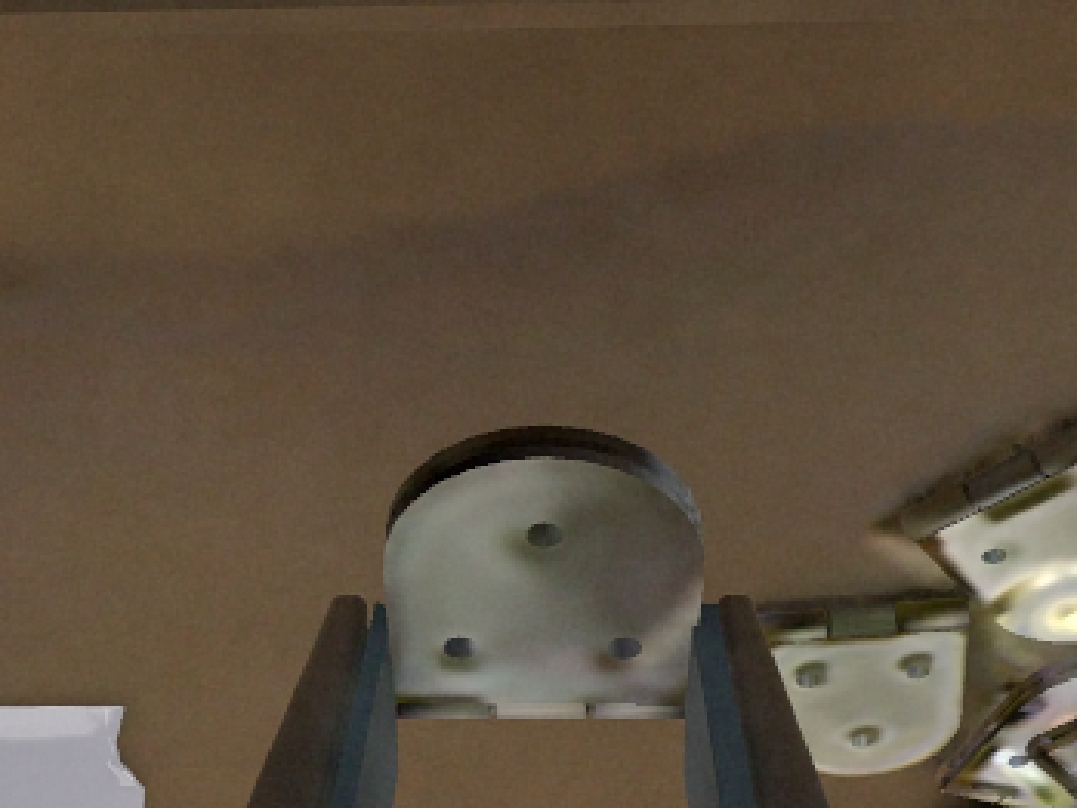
The hinge at (x=597, y=615) is approximately 3.2 centimeters in width.
The image puts the hinge at (x=597, y=615) at a depth of 17.8 centimeters.
